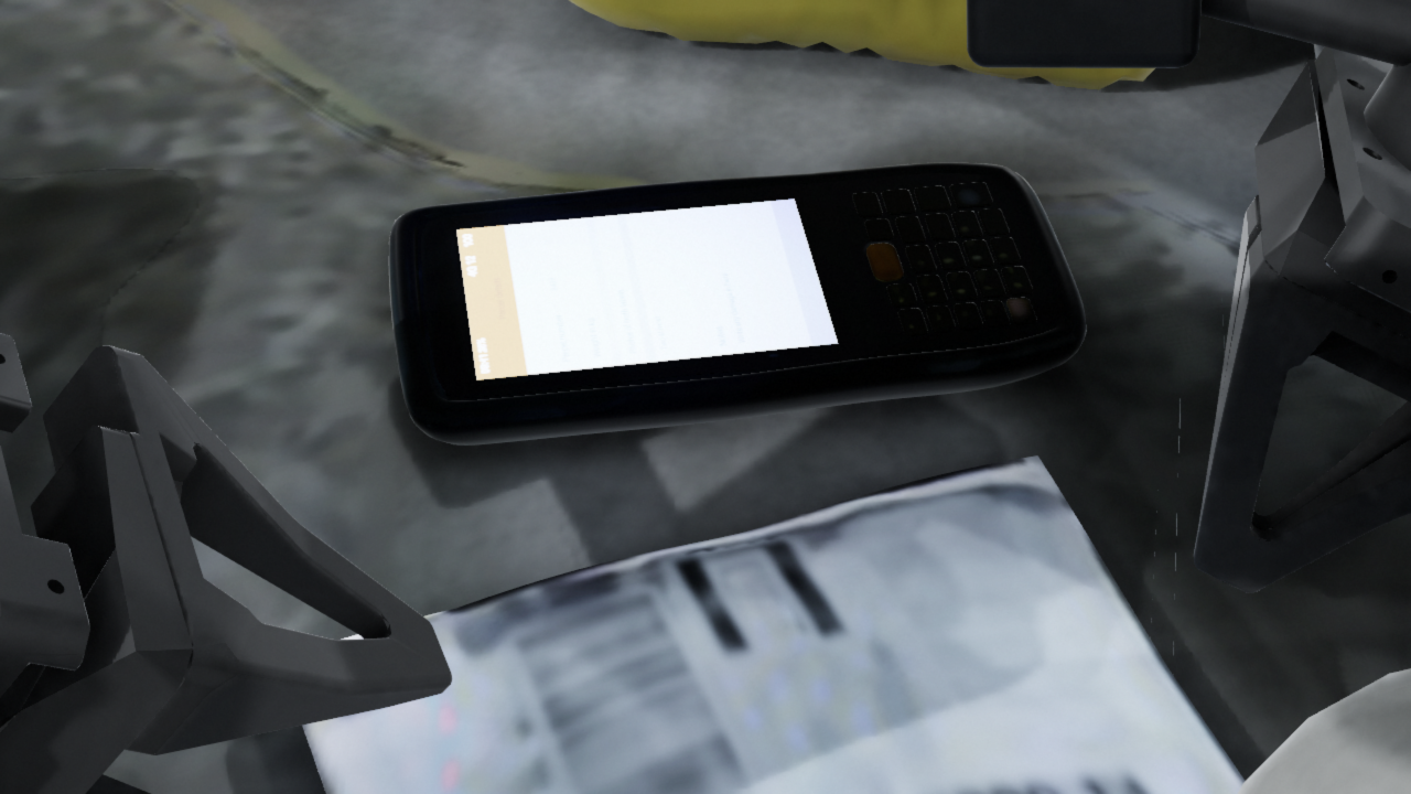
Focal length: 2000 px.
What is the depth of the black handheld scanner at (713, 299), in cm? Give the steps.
Physical size ~ 16.7 cm
Edges: (393, 331), (1068, 265)
Apparent size = sqrt((1068 - 393)**2 + (331 - 265)**2) = 678 px
Depth = focal length * physical size / apparent size = 2000 * 16.7 / 678 = 49.3 cm
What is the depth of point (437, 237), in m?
0.499
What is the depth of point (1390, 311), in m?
0.373
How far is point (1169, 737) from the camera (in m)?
0.416
